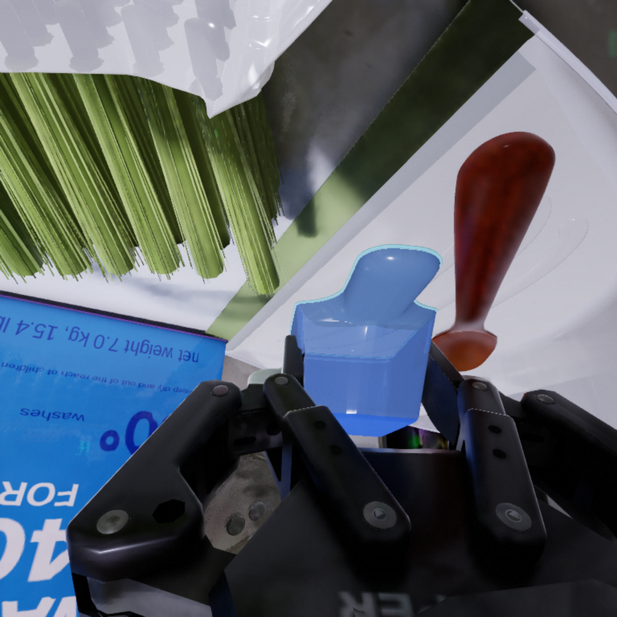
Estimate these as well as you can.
the point at (320, 51) distance from lens: 0.081 meters
relative depth the blue scoop seen at (351, 344) wrt the point at (454, 496): 0.063 meters
Euclidean the blue scoop seen at (351, 344)–the point at (34, 565): 0.141 meters
the point at (214, 584)/the point at (96, 318) farther from lens: the point at (96, 318)
